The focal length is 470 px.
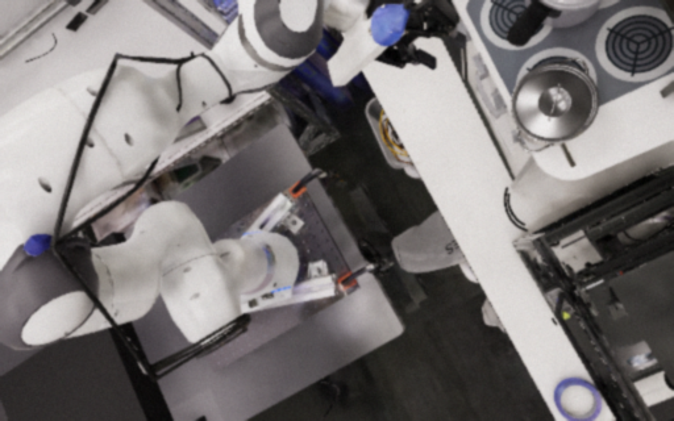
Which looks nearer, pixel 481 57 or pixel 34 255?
pixel 34 255

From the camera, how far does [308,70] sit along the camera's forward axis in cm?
181.9

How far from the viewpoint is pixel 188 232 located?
2.498 feet

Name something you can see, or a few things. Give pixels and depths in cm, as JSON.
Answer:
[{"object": "grey pot", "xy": [528, 25], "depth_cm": 68.6}, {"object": "silver metal lid", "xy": [550, 90], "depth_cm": 69.2}, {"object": "blue tape roll", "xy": [594, 412], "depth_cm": 113.2}]

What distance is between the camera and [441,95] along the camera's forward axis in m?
1.313

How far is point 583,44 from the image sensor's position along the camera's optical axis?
0.736 meters

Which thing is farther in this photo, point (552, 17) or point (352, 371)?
point (352, 371)

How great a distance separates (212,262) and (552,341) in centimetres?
90.1

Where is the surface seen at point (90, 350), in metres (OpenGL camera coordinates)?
(-0.648, -0.368, -1.225)

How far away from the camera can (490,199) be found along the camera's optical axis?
4.127ft

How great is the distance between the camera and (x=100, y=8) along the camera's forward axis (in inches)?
72.51

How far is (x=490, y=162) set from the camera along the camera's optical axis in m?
1.264

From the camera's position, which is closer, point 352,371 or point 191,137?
point 191,137

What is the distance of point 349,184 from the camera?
2.284m

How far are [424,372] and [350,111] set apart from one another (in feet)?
4.225

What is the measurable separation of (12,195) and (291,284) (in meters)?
0.726

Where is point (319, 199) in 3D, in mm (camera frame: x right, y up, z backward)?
(-44, 28, -1165)

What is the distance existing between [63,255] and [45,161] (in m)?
0.086
